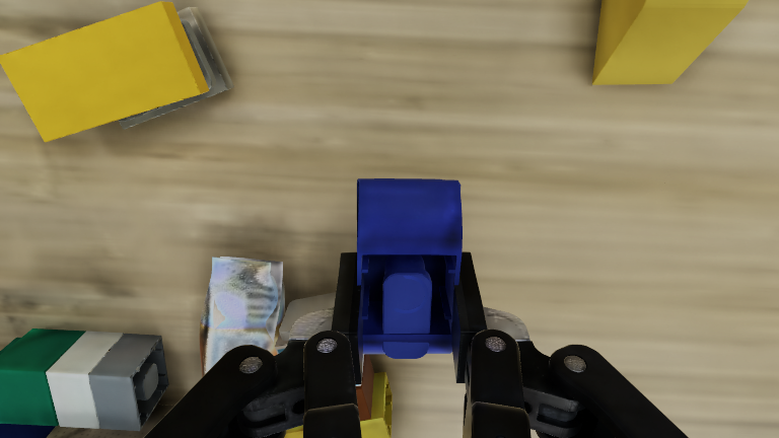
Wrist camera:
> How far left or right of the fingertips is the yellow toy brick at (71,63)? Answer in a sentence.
Taken left-right from the claw, the yellow toy brick at (71,63) is located 11.6cm left.
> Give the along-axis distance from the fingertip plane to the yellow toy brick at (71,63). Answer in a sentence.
The axial distance from the jaws to the yellow toy brick at (71,63) is 4.2cm.
